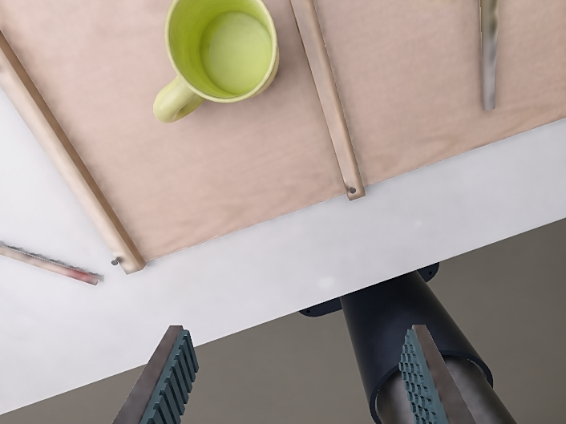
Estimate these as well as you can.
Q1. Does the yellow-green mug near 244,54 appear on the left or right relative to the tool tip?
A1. Left for the yellow-green mug near 244,54.

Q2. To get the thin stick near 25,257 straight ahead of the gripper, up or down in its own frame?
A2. Shift down.

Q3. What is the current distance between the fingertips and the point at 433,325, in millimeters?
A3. About 326 millimeters straight-line.

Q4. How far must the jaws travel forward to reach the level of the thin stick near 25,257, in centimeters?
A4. Something like 21.1 centimeters.

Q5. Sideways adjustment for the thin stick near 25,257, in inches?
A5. It comes to 13.0 inches to the left.

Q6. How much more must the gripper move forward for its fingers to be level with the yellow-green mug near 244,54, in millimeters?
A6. Approx. 253 millimeters.

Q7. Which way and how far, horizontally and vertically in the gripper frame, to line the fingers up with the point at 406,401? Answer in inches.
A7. Shift 4.3 inches to the right and 9.1 inches down.

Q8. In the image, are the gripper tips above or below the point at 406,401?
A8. In the image, the gripper tips are above the point at 406,401.

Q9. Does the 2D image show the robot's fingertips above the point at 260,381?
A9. Yes.

